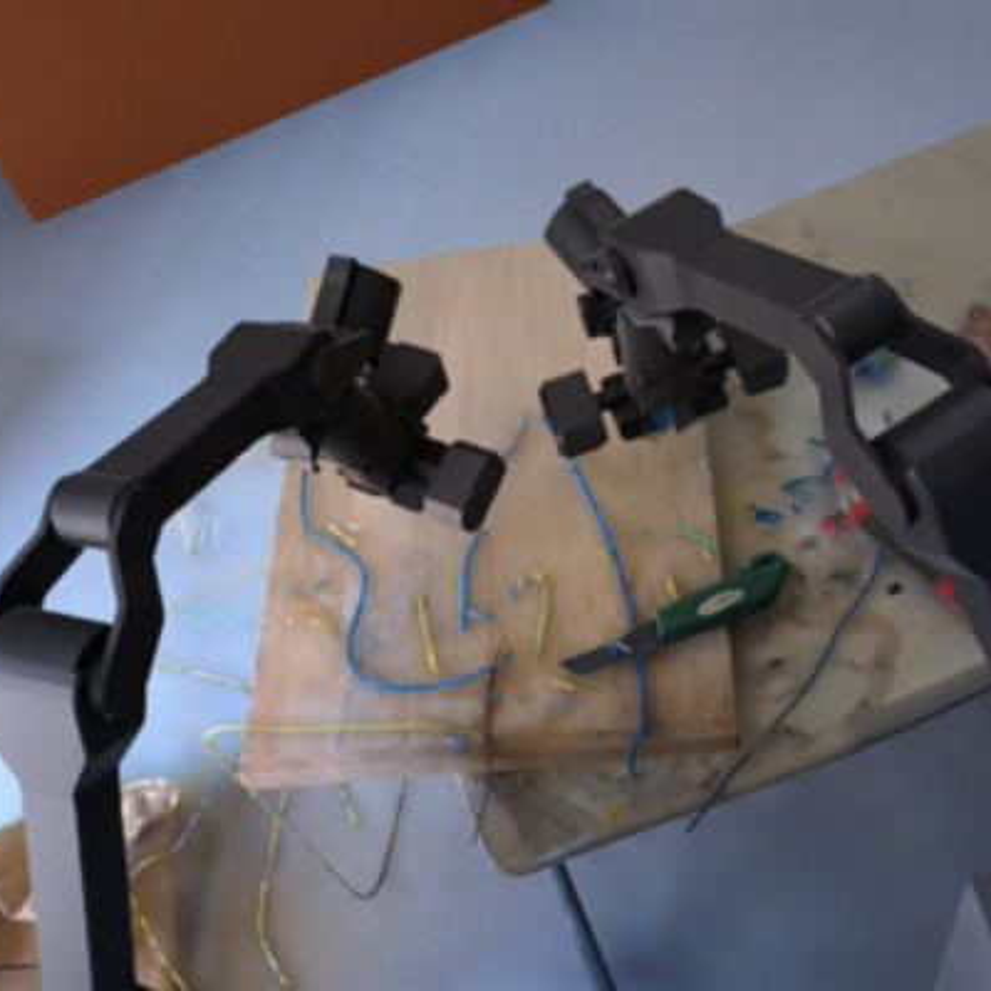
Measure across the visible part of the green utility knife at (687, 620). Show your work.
Physical size: about 18.8 cm
Edge pixels: (582, 676), (790, 567)
Apparent size = sqrt((790 - 582)^2 + (676 - 567)^2) = 235 px
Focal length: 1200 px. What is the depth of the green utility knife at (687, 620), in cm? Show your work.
Depth = focal length * physical size / apparent size = 1200 * 18.8 / 235 = 96.0 cm
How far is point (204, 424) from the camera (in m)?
0.679
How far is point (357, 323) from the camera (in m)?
0.833
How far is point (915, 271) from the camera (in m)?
1.156
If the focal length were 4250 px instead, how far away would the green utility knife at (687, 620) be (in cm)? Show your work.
Depth = focal length * physical size / apparent size = 4250 * 18.8 / 235 = 340.0 cm
